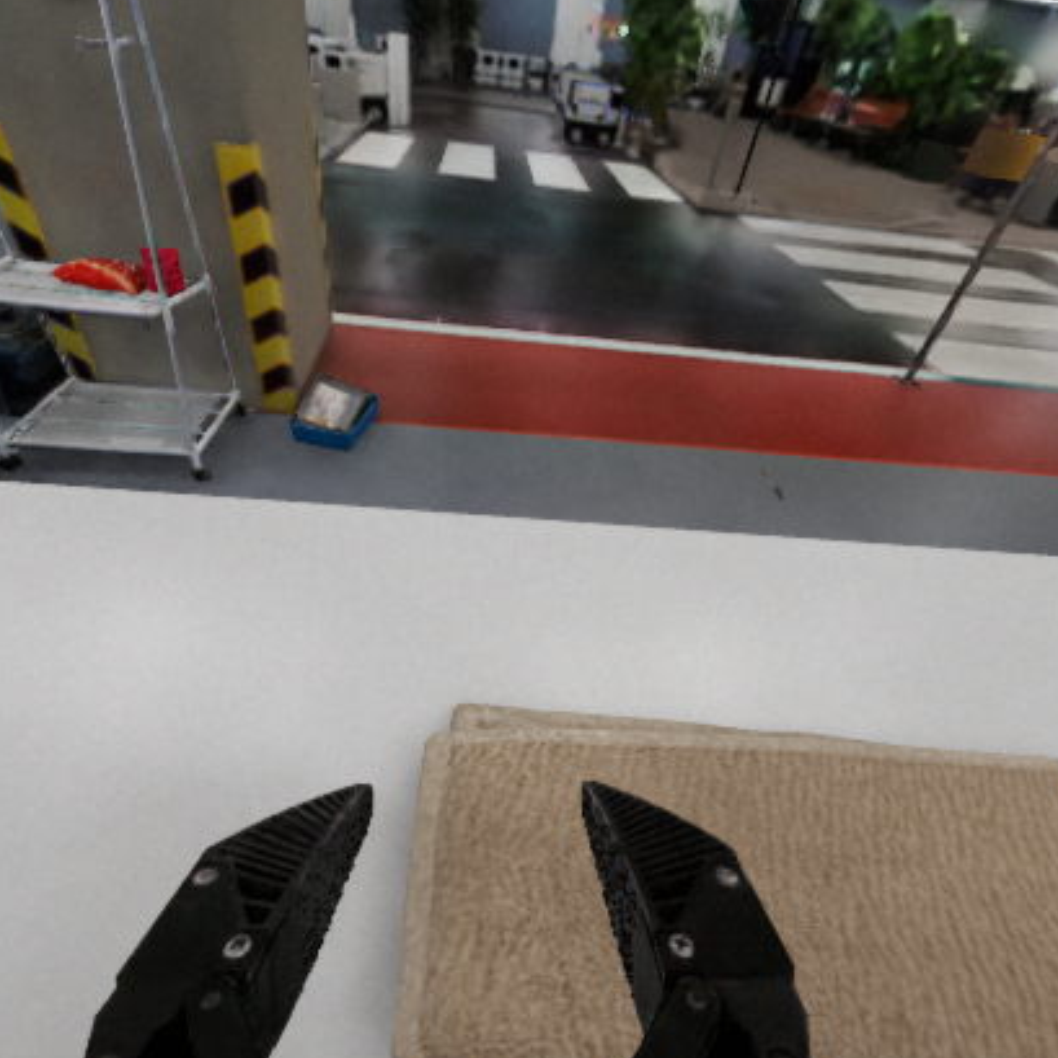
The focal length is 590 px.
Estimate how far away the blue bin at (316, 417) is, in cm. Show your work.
Physical size ≈ 24.3 cm
Edges: (316, 444), (353, 385)
Size in pixels = √((353 - 316)² + (444 - 385)²) = 70 px
Distance from the camera = focal length × physical size / size in pixels = 590 × 24.3 / 70 = 204.8 cm
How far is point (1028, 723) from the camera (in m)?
0.40
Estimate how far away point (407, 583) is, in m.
0.43
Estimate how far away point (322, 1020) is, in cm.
24.4
